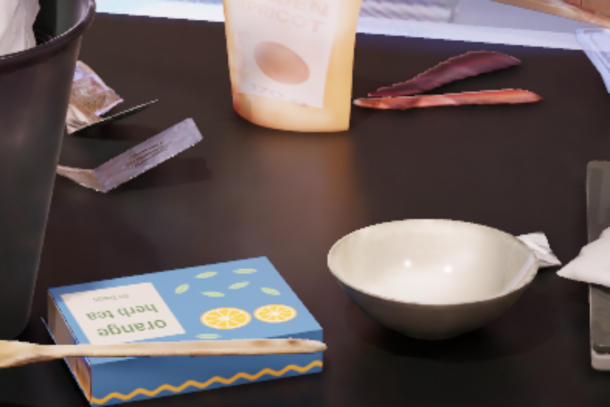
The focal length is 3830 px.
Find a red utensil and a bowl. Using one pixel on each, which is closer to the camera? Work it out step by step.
Red utensil: pixel (519, 97), depth ≈ 356.1 cm
Bowl: pixel (398, 281), depth ≈ 315.4 cm
Comparison: 315.4 < 356.1
Answer: bowl
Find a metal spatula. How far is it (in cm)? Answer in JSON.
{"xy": [79, 123], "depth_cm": 351.3}
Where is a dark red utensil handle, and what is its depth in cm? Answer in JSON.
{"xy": [444, 72], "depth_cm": 361.8}
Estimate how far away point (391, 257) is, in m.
3.162
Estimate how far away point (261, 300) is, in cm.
307.4
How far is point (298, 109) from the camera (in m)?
3.492
